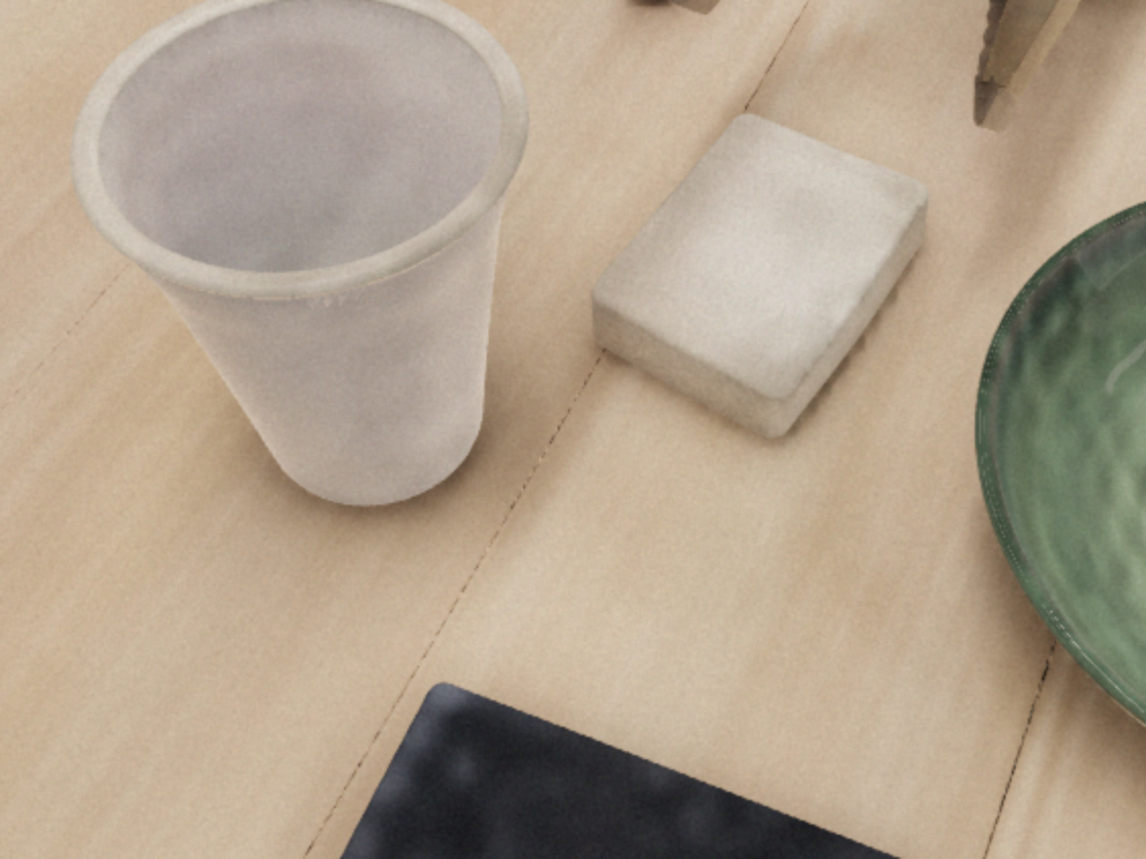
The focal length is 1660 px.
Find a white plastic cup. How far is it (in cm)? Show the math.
Pixel: (273, 169)
Opposite edges: (195, 4), (484, 376)
Span in the image = √((484 - 195)² + (376 - 4)²) = 471 px
Actual span ≈ 12.0 cm
Distance = focal length · actual span / span in the image = 1660 · 12.0 / 471 = 42.3 cm
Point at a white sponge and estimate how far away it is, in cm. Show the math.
Pixel: (727, 290)
Opposite edges: (664, 199), (862, 332)
Span in the image = √((862 - 664)² + (332 - 199)²) = 239 px
Actual span ≈ 7.5 cm
Distance = focal length · actual span / span in the image = 1660 · 7.5 / 239 = 52.1 cm
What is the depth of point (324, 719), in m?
0.44
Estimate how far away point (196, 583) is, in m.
0.46
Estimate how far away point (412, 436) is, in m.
0.45
